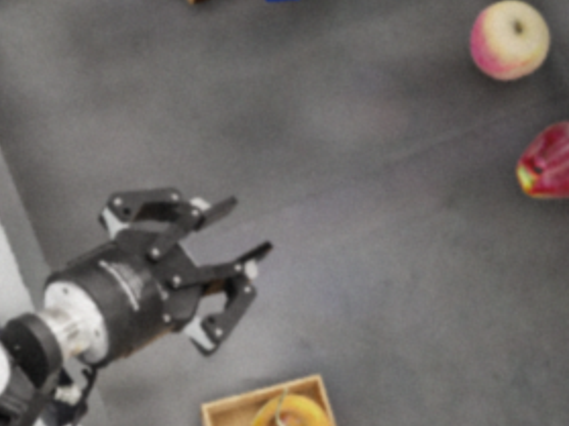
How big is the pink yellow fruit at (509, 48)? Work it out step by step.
Real size ≈ 8.0 cm
Opposite edges: (509, 0), (509, 78)
Apparent size = 78 - 0 = 78 px
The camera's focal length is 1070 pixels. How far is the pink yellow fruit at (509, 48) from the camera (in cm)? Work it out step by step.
Depth = focal length * real size / apparent size = 1070 * 8.0 / 78 = 109.7 cm
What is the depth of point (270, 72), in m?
1.14
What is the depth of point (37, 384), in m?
0.72
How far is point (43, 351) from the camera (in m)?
0.69
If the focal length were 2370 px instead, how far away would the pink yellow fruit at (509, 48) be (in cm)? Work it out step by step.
Depth = focal length * real size / apparent size = 2370 * 8.0 / 78 = 243.1 cm
